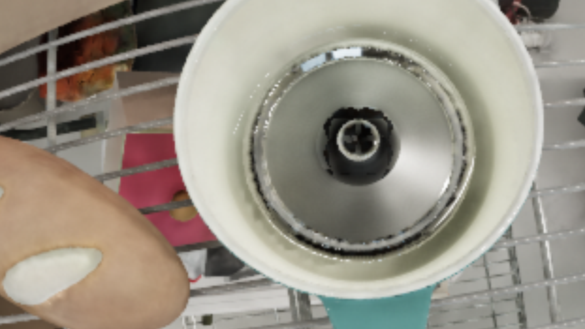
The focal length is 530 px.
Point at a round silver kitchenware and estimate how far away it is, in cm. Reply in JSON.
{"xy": [354, 194], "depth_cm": 22.1}
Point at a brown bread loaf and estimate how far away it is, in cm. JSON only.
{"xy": [79, 281], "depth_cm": 17.6}
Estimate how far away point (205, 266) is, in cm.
55.3
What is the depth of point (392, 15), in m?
0.218
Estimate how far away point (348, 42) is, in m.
0.225
